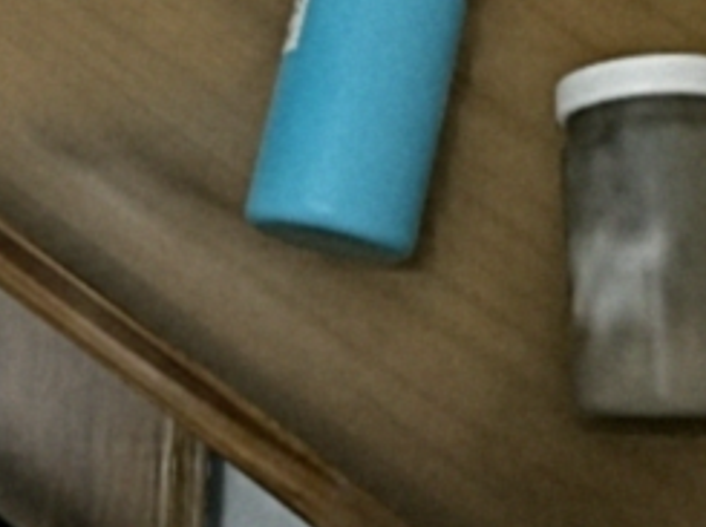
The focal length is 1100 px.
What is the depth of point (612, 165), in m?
0.258
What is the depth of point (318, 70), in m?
0.258
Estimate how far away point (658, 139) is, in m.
0.254
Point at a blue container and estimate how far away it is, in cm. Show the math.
Pixel: (364, 188)
Opposite edges: (280, 74), (443, 110)
Apparent size = sqrt((443 - 280)^2 + (110 - 74)^2) = 167 px
True size: about 4.0 cm
Distance from the camera = focal length * true size / apparent size = 1100 * 4.0 / 167 = 26.3 cm
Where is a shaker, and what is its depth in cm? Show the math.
Pixel: (658, 159)
Opposite edges: (650, 95), (666, 417)
Apparent size = sqrt((666 - 650)^2 + (417 - 95)^2) = 322 px
True size: about 7.4 cm
Distance from the camera = focal length * true size / apparent size = 1100 * 7.4 / 322 = 25.3 cm
